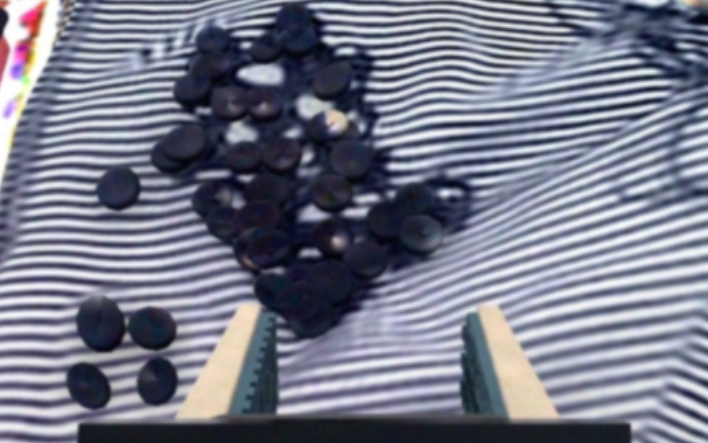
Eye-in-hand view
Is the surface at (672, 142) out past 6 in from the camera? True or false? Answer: true
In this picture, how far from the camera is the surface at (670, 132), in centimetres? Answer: about 26.5 cm
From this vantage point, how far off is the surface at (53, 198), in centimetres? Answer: about 29.4 cm
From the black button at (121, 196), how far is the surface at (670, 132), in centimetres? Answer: about 18.1 cm
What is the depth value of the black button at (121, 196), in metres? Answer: about 0.283 m
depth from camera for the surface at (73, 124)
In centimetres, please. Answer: about 31.0 cm
